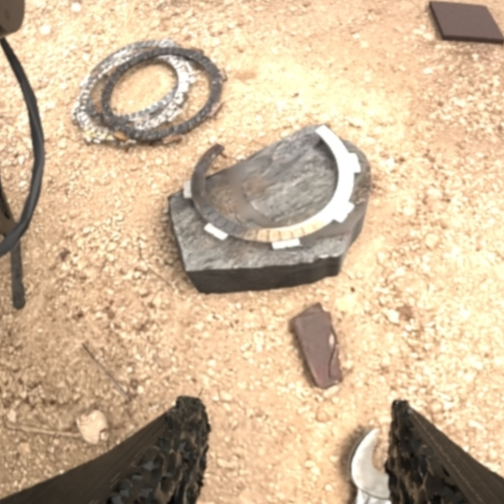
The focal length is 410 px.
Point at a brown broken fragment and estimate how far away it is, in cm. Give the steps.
Position in the image: (306, 329)
Edges: (307, 308), (335, 385)
Span in the image = √((335 - 307)² + (385 - 308)²) = 82 px
Physical span ≈ 5.1 cm
Depth = focal length × physical span / span in the image = 410 × 5.1 / 82 = 25.5 cm
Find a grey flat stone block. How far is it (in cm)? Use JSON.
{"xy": [250, 200], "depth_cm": 26.7}
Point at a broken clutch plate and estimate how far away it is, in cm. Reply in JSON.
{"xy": [232, 229], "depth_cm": 24.9}
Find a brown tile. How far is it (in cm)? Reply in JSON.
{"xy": [447, 16], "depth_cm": 39.1}
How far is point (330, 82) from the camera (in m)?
0.357
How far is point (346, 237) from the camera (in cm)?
25.0
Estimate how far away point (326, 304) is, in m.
0.264
